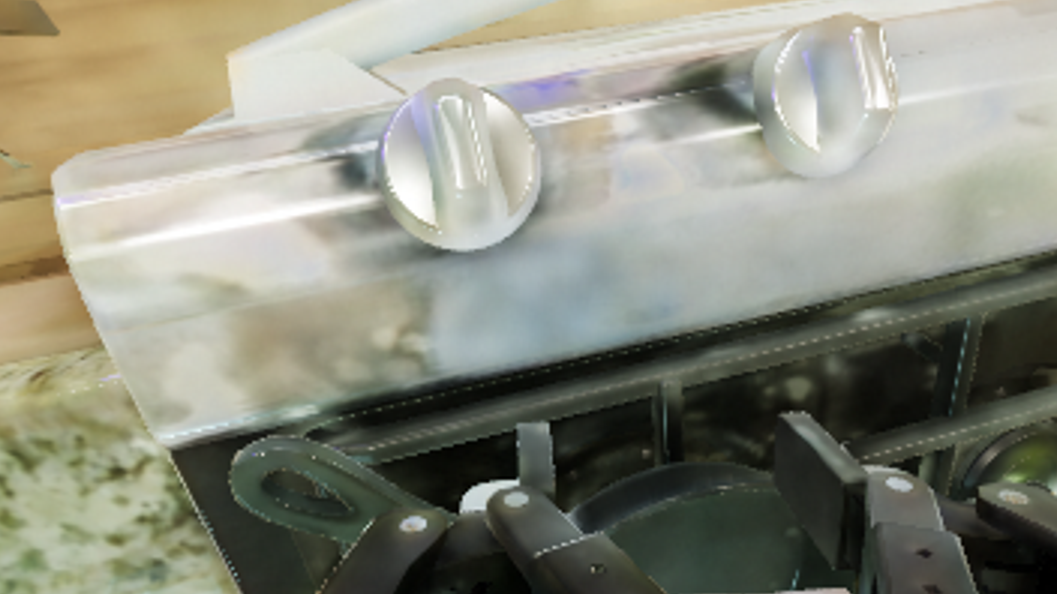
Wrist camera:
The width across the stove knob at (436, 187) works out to 4.8 cm.
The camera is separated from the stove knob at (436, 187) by 18.0 cm.
